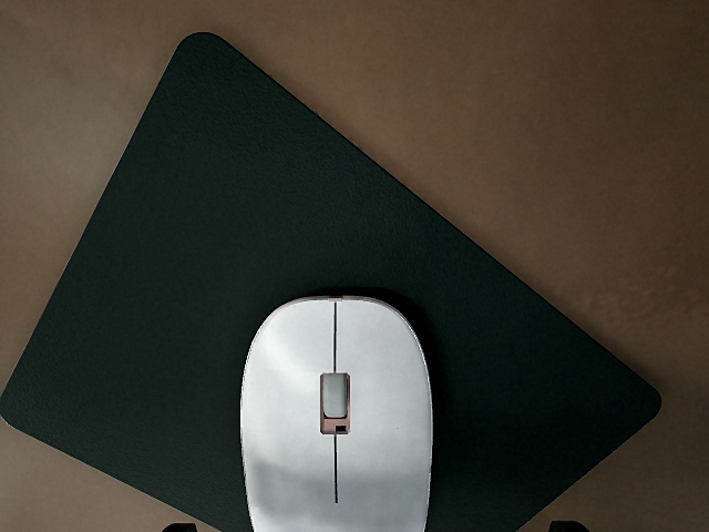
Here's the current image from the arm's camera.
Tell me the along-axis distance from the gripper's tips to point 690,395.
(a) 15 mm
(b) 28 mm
(b)
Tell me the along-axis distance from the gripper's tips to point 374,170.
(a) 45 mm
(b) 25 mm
(b)
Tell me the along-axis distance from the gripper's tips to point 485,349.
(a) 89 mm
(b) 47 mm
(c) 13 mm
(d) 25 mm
(d)
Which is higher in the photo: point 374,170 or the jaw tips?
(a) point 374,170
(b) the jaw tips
(a)
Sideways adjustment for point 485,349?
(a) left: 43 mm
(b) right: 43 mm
(b)
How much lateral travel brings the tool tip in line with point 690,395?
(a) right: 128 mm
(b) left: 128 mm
(a)
